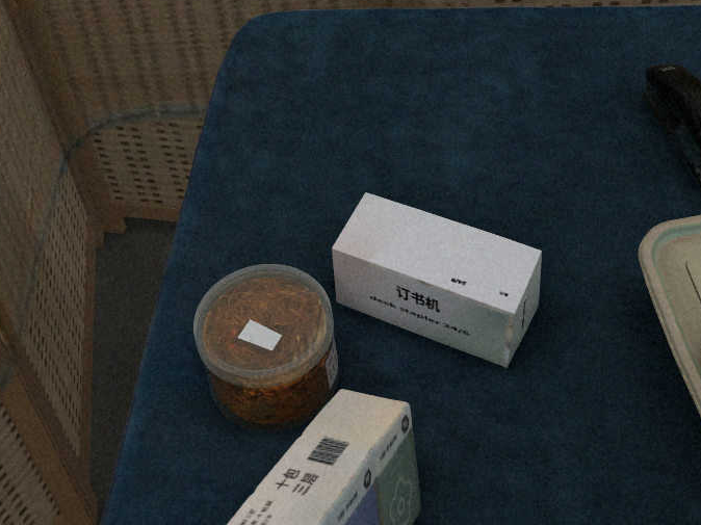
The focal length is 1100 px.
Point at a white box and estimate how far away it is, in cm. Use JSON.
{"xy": [437, 278], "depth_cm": 69.6}
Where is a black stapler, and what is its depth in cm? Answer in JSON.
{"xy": [686, 122], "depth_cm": 80.0}
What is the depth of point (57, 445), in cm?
134.5
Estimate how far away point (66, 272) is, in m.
1.563
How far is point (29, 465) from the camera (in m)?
1.316
